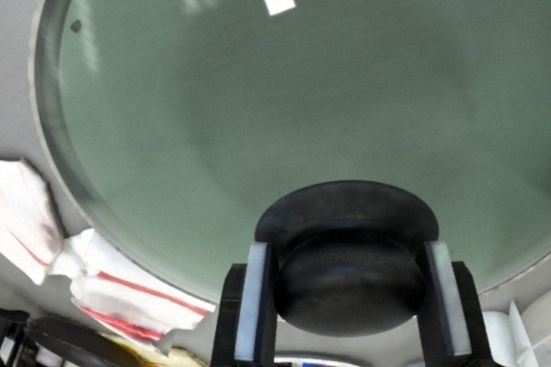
- For the next grasp on the white towel seen at [28, 241], shift left or shift right?
= left
- I need the approach-axis distance from the fingertips to the white towel seen at [28, 241]. (Unit: centimeters)
= 9.5
